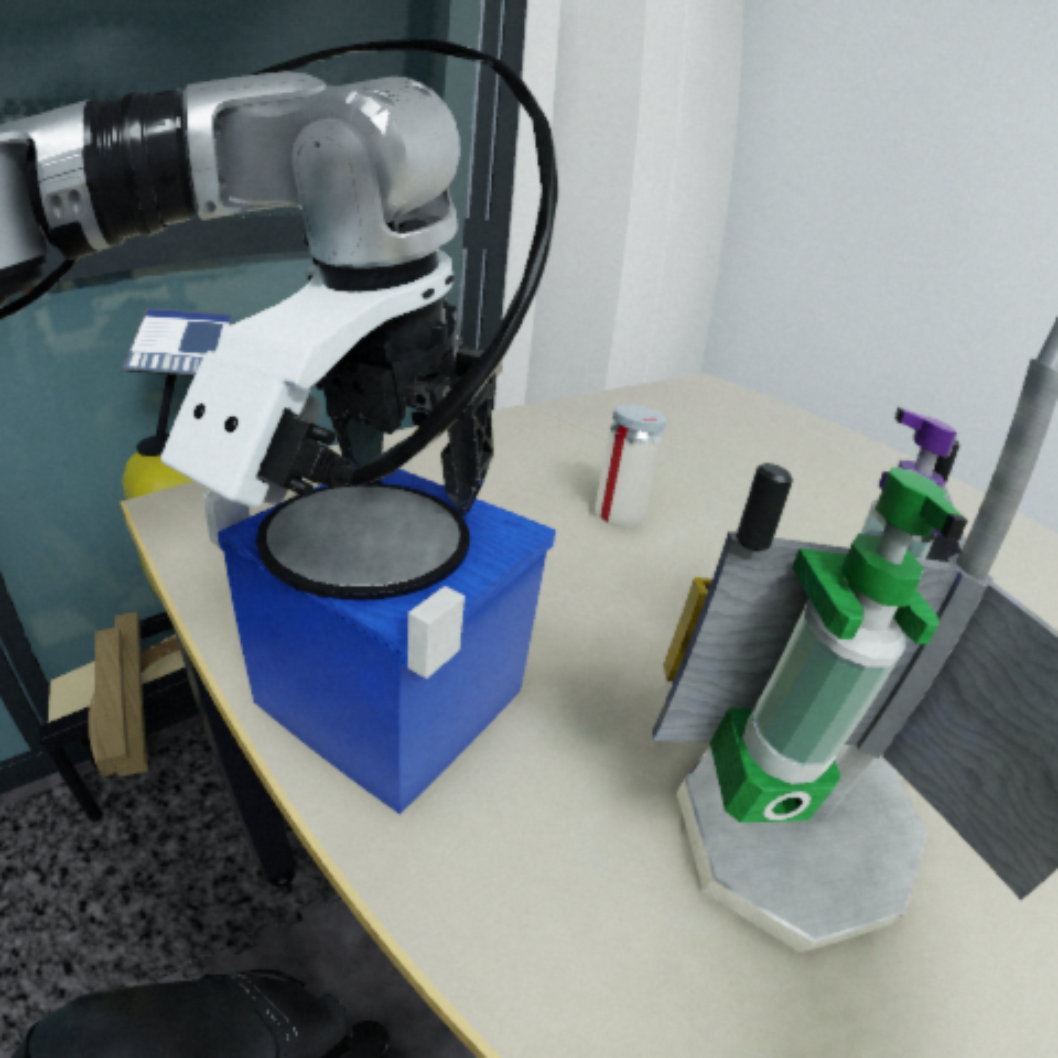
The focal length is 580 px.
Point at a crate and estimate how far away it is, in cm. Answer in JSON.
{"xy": [338, 671], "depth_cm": 25.5}
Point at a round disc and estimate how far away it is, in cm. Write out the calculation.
Position in the image: (424, 530)
Edge pixels: (256, 541), (468, 541)
Size in the image = 468 - 256 = 212 px
Real size ≈ 10.1 cm
Distance = focal length · real size / size in the image = 580 · 10.1 / 212 = 27.6 cm
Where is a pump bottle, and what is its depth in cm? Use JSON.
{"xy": [847, 677], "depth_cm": 15.8}
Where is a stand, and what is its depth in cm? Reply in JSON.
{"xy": [1032, 688], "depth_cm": 14.5}
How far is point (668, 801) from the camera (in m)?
0.291
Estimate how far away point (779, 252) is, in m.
1.290
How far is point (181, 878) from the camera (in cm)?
88.4
